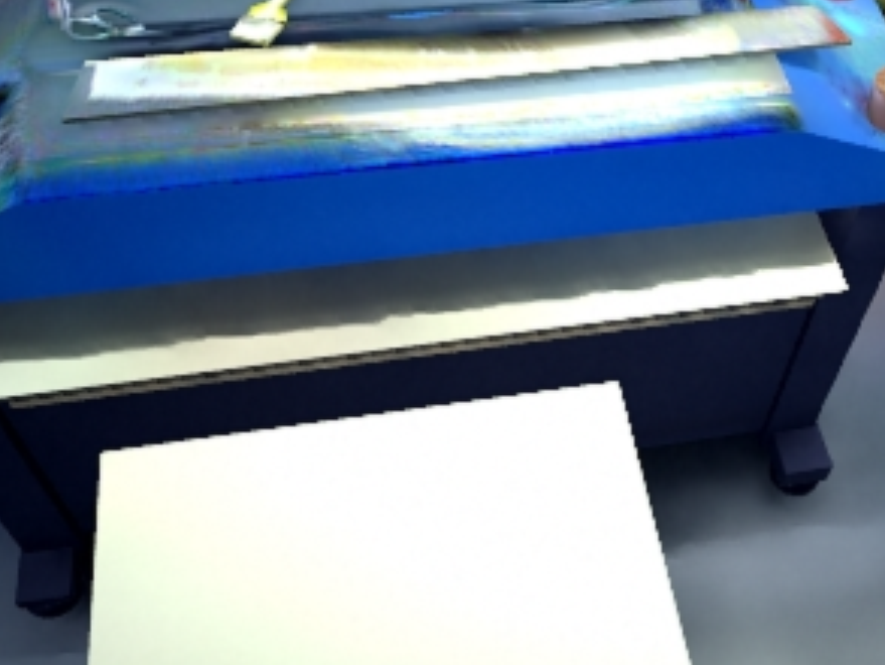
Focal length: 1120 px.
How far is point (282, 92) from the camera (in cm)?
170.7
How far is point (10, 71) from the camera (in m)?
1.717
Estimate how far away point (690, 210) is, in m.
1.881
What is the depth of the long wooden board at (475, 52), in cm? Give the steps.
Actual size: about 121.0 cm
Endpoints: (72, 93), (827, 17)
Apparent size = sqrt((827 - 72)^2 + (93 - 17)^2) = 759 px
Depth = focal length * actual size / apparent size = 1120 * 121.0 / 759 = 178.6 cm
